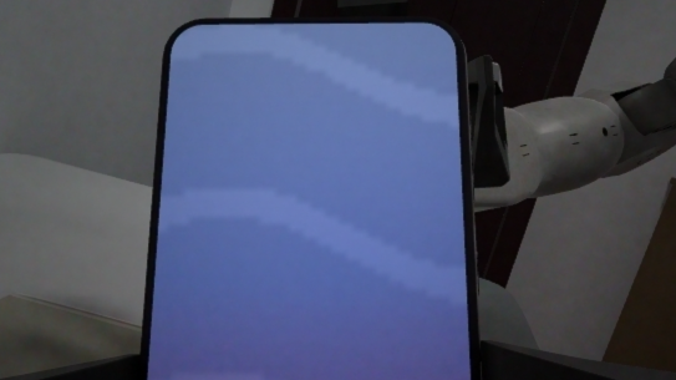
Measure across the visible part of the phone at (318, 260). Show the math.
True size ~ 6.8 cm
Edges: (147, 260), (478, 260)
Apparent size = 478 - 147 = 331 px
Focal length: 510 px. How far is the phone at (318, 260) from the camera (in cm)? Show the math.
Distance = focal length * true size / apparent size = 510 * 6.8 / 331 = 10.5 cm
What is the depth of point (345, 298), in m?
0.103
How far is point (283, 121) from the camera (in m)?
0.111
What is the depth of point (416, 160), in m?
0.109
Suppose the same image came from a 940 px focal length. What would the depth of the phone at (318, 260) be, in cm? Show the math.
Distance = focal length * true size / apparent size = 940 * 6.8 / 331 = 19.3 cm
